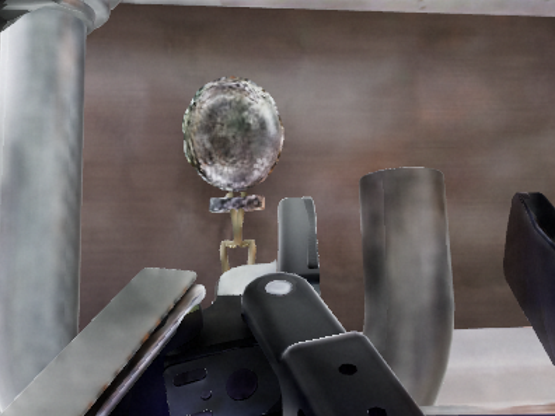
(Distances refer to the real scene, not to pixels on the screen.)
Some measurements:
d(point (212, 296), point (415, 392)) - 0.16 m
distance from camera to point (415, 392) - 0.15 m
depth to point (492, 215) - 0.32 m
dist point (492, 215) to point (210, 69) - 0.14 m
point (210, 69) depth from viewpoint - 0.33 m
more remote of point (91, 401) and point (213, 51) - point (213, 51)
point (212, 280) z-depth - 0.31 m
